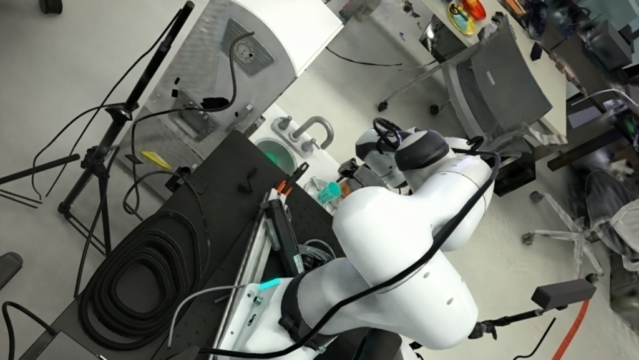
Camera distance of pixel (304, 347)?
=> 846 mm
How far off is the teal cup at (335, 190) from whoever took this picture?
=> 1563 mm
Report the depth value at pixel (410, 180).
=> 986 mm
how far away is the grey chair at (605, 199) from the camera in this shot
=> 2868 mm
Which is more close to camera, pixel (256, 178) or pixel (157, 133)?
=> pixel (256, 178)
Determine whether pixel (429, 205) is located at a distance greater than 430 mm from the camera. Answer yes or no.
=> yes
